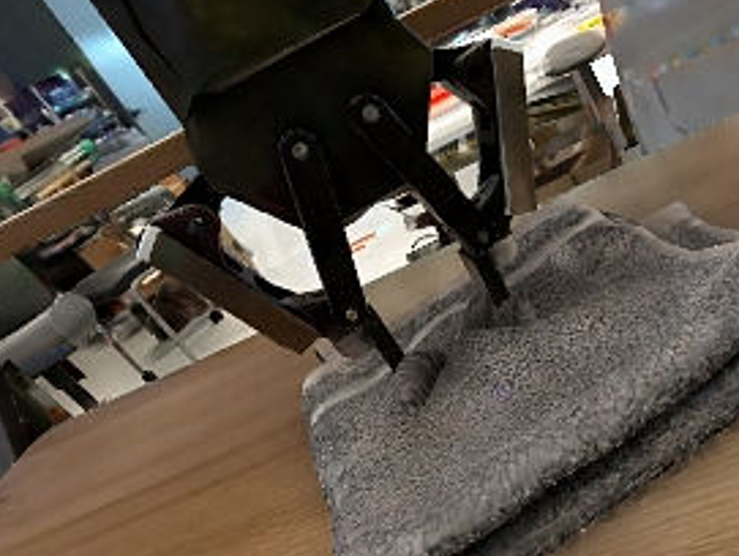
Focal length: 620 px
When the point at (454,374) and the gray cloth at (470,470) are compared by camera distance, the farther is the point at (454,374).
Between the point at (404,481) and the point at (91,322), the more distant from the lens is the point at (91,322).
The point at (344,470) appears at a camera distance of 23.0 centimetres.
The camera sees the point at (293,505) at a depth of 25.6 centimetres.
